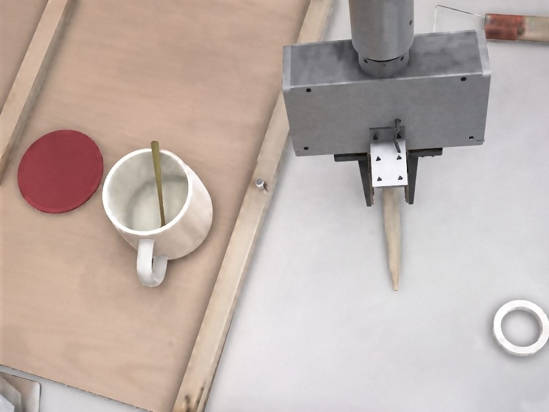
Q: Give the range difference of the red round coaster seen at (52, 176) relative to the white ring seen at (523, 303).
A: About 111 mm
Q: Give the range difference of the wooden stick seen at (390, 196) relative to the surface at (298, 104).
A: About 152 mm
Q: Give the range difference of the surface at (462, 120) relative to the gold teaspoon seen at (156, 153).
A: About -106 mm
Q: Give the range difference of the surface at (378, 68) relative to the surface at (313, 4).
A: About -243 mm
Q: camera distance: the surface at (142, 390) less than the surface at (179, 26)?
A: Yes
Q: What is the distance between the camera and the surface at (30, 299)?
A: About 794 mm
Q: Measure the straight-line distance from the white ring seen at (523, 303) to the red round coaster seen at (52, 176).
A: About 462 mm
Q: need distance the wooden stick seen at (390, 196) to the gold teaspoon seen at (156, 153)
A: About 217 mm
